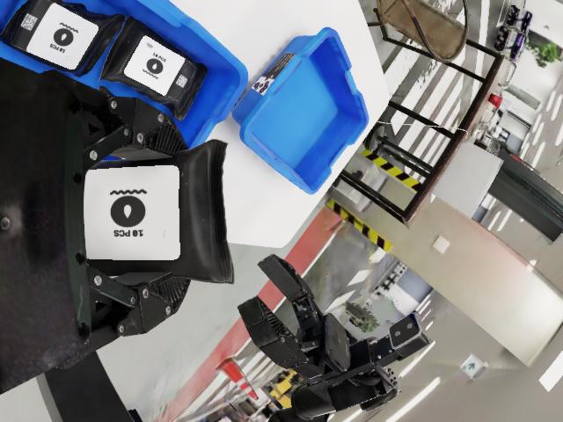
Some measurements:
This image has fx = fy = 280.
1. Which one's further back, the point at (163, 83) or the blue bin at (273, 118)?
the blue bin at (273, 118)
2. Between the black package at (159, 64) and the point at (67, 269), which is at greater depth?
the black package at (159, 64)
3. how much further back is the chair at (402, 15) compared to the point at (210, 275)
about 964 millimeters
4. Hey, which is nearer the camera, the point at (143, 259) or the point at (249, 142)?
the point at (143, 259)
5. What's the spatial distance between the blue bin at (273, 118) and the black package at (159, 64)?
about 272 millimeters
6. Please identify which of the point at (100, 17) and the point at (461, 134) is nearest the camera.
the point at (100, 17)
